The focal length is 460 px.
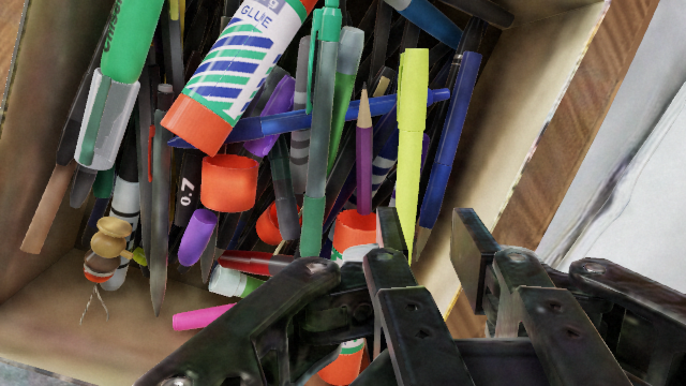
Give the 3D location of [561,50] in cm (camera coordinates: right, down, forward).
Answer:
(9.1, -5.9, 19.1)

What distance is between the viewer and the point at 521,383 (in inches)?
3.26

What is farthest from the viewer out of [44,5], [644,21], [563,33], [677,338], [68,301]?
[644,21]

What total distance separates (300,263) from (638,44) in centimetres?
27.7

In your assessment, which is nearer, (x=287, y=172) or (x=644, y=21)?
(x=287, y=172)

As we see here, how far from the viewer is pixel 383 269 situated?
11.8 cm

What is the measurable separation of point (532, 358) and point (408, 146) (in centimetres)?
13.1

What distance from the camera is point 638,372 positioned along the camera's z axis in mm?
115

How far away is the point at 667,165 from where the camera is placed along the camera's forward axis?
570mm

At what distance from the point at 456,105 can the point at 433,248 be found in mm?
76

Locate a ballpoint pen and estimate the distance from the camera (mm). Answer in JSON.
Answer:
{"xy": [313, 219], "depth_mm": 223}

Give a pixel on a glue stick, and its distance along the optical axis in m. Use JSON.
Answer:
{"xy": [241, 54], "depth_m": 0.192}

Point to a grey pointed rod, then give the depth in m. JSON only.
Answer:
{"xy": [161, 227], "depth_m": 0.237}

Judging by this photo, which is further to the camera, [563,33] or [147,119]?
[147,119]

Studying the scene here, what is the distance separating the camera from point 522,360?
0.089 metres

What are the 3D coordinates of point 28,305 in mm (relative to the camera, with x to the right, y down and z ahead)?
(-161, 57, 234)

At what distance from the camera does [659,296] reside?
10.7 centimetres

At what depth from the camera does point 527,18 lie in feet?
0.756

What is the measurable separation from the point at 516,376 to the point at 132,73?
182 millimetres

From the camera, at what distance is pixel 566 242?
0.701 metres
